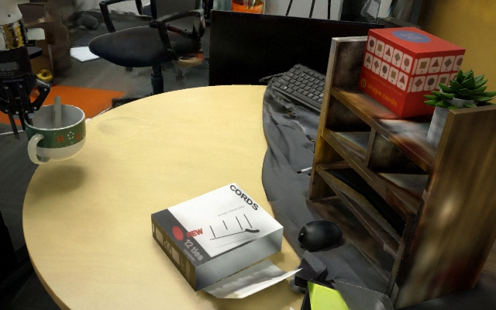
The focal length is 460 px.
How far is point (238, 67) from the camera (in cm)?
166.0
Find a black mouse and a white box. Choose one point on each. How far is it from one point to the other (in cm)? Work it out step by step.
Black mouse: pixel (326, 235), depth ~ 84.6 cm
White box: pixel (201, 225), depth ~ 81.0 cm
Offset in the image plane ~ 22.9 cm
Depth offset = 84.6 - 81.0 = 3.6 cm
Total distance = sqrt(offset in the image plane**2 + depth offset**2) = sqrt(22.9**2 + 3.6**2) = 23.2 cm
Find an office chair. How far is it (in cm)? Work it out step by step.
Position in the image: (170, 29)
Edges: (94, 55), (202, 55)
Size in pixels = 202 - 94 = 108 px
Physical size ~ 57.1 cm
Distance from the camera = focal length * physical size / size in pixels = 460 * 57.1 / 108 = 243.2 cm
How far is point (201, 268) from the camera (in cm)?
79.6
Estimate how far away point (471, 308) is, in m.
0.749
